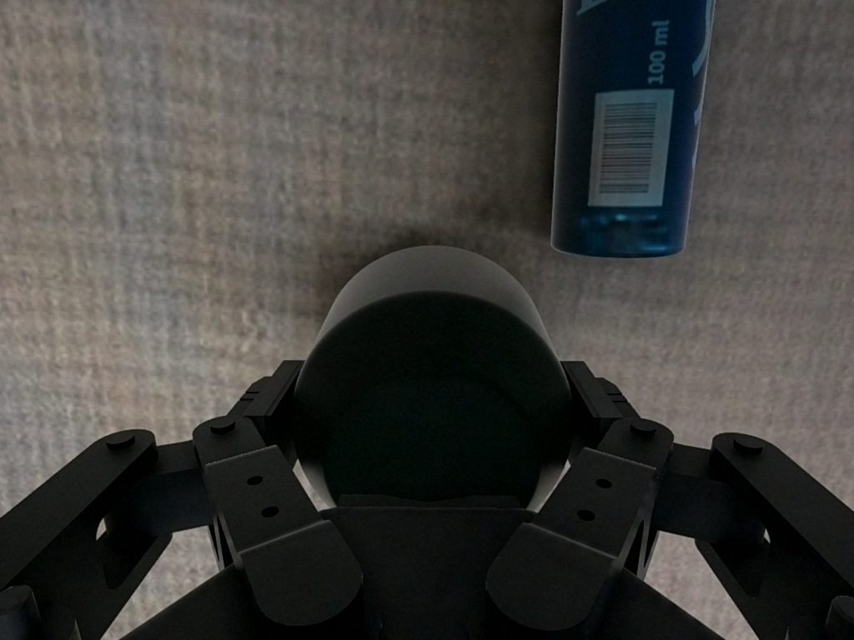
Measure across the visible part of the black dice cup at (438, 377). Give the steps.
Actual size ≈ 6.3 cm
Endpoints: (298, 375), (567, 379)
Size in pixels = √((567 - 298)² + (379 - 375)²) = 269 px
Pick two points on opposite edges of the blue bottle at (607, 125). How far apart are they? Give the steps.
Actual size ≈ 3.9 cm
Endpoints: (557, 123), (699, 131)
Size in pixels = √((699 - 557)² + (131 - 123)²) = 142 px
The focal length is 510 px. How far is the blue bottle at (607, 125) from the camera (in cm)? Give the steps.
Depth = focal length × actual size / size in pixels = 510 × 3.9 / 142 = 14.0 cm
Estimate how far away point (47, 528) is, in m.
0.079
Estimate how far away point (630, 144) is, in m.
0.140
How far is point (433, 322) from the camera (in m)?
0.112
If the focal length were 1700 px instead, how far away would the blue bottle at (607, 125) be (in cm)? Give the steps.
Depth = focal length × actual size / size in pixels = 1700 × 3.9 / 142 = 46.7 cm
